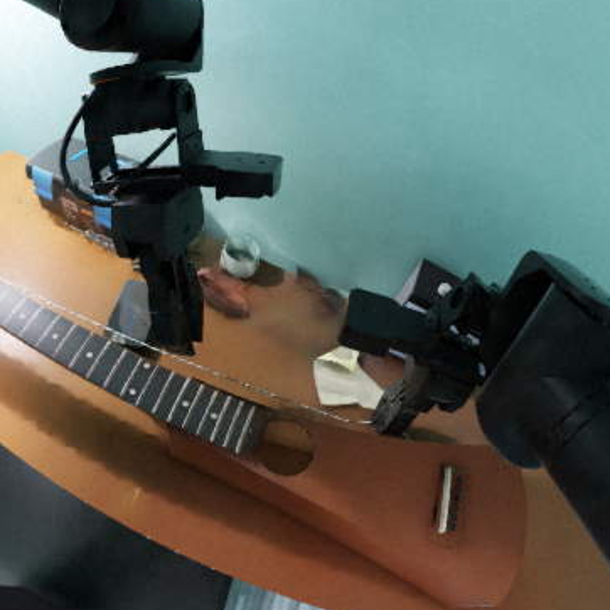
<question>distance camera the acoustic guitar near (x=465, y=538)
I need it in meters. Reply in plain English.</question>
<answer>Close to 0.359m.</answer>
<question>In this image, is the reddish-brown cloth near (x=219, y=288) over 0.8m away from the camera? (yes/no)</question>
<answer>No.</answer>
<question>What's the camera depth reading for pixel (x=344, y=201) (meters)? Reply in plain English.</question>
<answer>That's 0.544m.</answer>
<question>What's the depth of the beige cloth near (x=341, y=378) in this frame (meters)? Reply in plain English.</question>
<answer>Approximately 0.554m.</answer>
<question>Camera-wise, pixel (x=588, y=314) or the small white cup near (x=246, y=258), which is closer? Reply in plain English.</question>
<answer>That's pixel (x=588, y=314).</answer>
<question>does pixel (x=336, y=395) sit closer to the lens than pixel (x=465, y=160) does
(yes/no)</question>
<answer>No.</answer>
